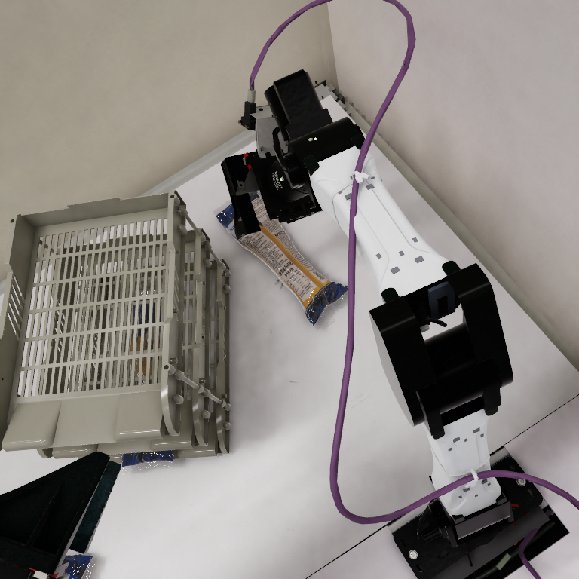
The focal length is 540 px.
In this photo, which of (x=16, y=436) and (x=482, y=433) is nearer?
(x=482, y=433)

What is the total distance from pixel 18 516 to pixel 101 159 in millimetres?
703

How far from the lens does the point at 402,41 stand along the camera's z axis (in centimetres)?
78.2

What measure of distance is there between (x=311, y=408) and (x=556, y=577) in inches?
15.31

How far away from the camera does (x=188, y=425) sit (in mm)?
740

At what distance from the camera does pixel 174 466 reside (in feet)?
2.77

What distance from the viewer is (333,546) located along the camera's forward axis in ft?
2.49

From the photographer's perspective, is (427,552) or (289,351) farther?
(289,351)

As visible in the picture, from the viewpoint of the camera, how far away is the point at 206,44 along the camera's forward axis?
883 mm

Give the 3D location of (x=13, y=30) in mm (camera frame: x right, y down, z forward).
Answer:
(-365, -342, 710)

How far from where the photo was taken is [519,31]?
552 millimetres

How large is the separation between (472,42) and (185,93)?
0.50 metres

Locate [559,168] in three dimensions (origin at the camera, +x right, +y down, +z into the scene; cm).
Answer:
(30.9, -13.9, 61.5)

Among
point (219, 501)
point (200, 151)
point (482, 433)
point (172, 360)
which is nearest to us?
point (482, 433)

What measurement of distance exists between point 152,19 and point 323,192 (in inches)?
19.09

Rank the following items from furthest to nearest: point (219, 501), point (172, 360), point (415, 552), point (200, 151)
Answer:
point (200, 151)
point (219, 501)
point (415, 552)
point (172, 360)

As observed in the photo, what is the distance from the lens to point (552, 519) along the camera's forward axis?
764 mm

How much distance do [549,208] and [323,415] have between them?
43.3cm

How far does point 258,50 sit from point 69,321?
1.853ft

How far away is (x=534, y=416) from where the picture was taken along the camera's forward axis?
777 mm

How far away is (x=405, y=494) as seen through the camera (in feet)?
2.52

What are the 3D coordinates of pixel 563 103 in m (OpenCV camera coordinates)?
(0.281, -0.191, 0.552)

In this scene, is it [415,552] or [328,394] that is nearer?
[415,552]
